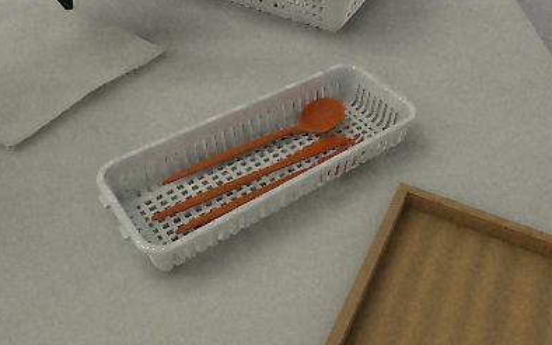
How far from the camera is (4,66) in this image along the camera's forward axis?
23.30 inches

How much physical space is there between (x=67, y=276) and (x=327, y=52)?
0.36 m

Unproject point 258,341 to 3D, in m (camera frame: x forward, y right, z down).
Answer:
(0.379, -0.011, 0.112)

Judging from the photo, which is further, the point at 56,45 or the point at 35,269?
the point at 56,45

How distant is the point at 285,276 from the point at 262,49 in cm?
30.3

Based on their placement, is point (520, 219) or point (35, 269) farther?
point (520, 219)

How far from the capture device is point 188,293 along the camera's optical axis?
404 mm

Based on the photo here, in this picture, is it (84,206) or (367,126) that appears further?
(367,126)

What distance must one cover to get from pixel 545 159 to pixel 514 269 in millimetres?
146

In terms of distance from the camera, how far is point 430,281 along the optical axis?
402mm

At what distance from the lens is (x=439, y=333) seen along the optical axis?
37.4cm

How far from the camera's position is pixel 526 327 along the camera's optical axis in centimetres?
37.7

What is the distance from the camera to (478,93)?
57.1 cm

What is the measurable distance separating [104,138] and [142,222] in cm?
11.7

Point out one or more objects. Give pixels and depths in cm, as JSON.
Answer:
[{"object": "small white tray", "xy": [130, 161], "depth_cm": 44.5}, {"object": "orange spoon", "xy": [320, 115], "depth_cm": 52.8}, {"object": "orange knife", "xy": [320, 145], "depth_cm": 50.1}]

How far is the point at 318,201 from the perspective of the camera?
465 mm

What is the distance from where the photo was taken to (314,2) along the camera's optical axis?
61.7cm

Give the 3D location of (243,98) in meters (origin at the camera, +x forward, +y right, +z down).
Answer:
(0.561, -0.033, -0.075)
